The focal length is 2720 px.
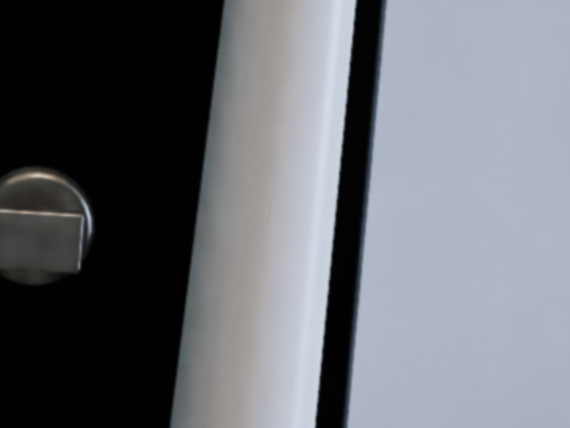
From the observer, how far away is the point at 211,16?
109.7cm

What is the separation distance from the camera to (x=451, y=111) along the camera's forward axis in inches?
38.39

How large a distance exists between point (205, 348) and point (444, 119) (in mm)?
305

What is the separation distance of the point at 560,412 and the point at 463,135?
0.361 ft

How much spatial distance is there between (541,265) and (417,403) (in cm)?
6.8

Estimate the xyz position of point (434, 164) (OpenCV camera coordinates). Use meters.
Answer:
(0.054, -0.018, 0.977)

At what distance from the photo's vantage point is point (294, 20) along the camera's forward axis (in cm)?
68.0

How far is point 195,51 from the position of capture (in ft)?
3.603

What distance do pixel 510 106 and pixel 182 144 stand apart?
17.4 centimetres

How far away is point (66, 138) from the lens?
43.01 inches

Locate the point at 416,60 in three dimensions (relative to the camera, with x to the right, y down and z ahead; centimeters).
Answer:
(4.7, -5.5, 97.0)

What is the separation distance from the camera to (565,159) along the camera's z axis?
0.986 meters

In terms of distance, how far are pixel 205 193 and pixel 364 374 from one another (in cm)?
30.1

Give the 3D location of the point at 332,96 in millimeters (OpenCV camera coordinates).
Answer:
(12, -30, 687)

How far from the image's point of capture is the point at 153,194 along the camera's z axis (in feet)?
3.618

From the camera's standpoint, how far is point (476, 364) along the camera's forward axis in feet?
3.249

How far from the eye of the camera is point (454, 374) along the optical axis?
0.989 m
